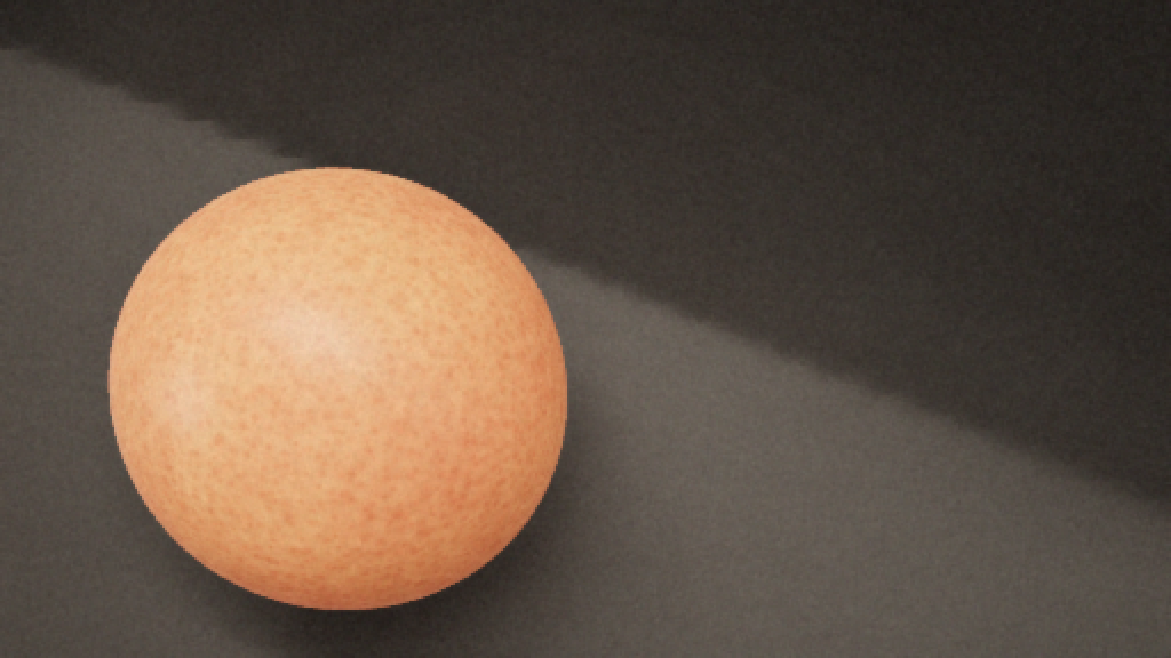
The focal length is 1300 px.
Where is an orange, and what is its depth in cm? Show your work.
Position in the image: (291, 432)
Edges: (109, 389), (566, 389)
Size in the image = 566 − 109 = 457 px
Physical size ≈ 7.2 cm
Depth = focal length × physical size ÷ size in the image = 1300 × 7.2 ÷ 457 = 20.5 cm
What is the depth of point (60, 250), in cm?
27.5
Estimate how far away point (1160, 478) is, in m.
0.260
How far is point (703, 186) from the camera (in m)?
0.279
